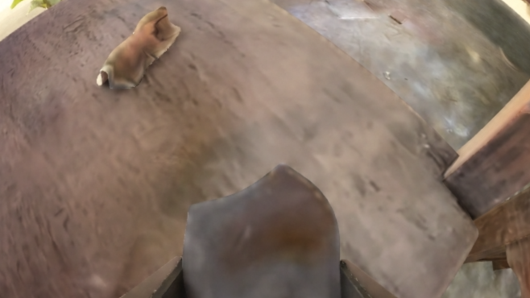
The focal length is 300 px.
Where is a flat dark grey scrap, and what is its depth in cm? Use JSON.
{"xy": [291, 271], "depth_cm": 8.5}
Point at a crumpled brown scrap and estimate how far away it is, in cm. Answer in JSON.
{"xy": [130, 55], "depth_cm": 17.6}
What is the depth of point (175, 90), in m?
0.177
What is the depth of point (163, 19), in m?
0.190
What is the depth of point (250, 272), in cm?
8.4
